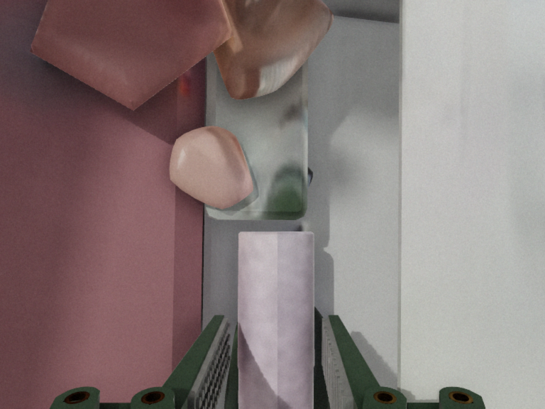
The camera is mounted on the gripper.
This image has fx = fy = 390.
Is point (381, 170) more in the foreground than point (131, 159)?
No

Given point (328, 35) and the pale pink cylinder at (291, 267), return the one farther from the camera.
Point (328, 35)

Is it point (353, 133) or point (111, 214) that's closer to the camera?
Point (111, 214)

